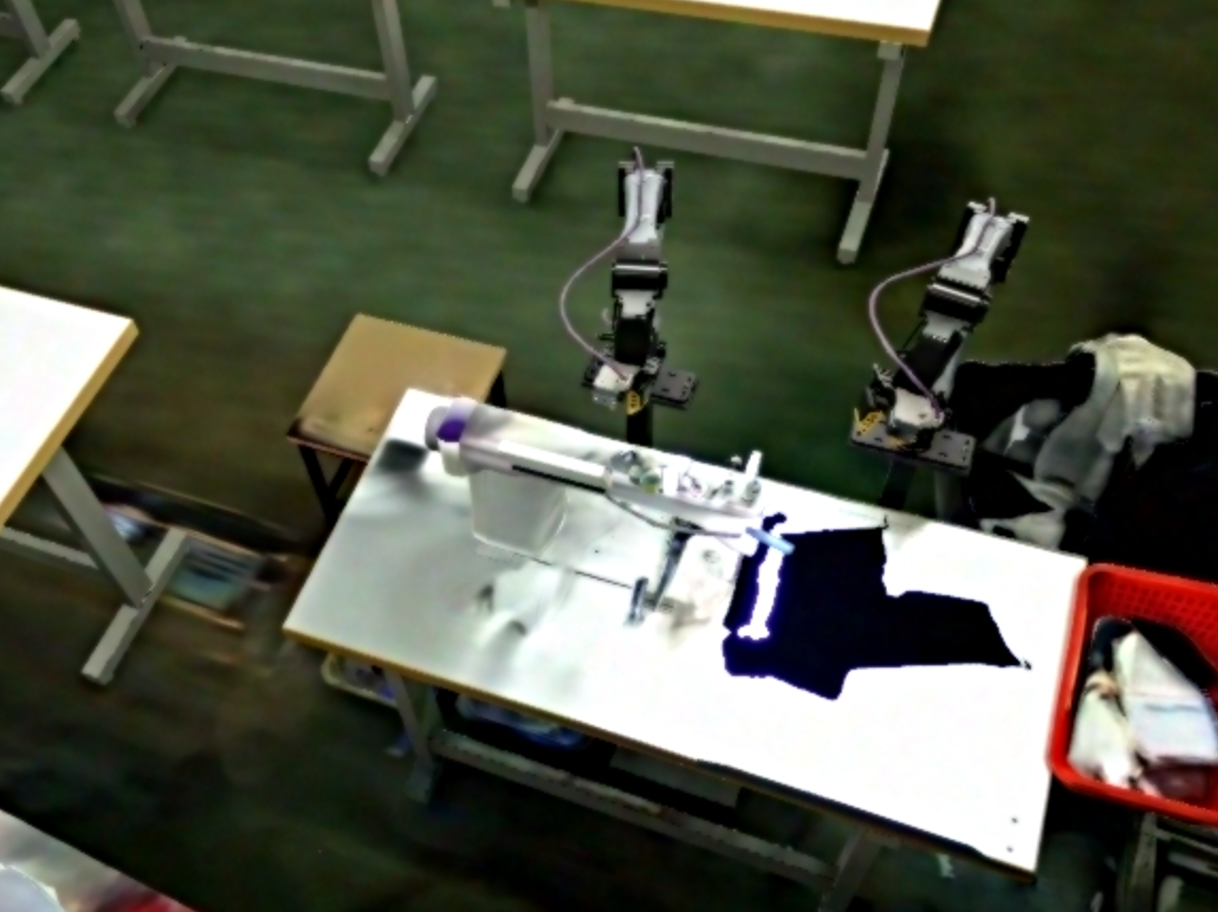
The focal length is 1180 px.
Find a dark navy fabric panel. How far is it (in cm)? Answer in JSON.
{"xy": [813, 630], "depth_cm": 193.6}
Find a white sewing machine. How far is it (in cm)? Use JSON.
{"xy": [504, 485], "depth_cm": 197.7}
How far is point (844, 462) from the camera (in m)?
3.04
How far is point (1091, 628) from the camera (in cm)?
199.2
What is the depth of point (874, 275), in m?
3.37
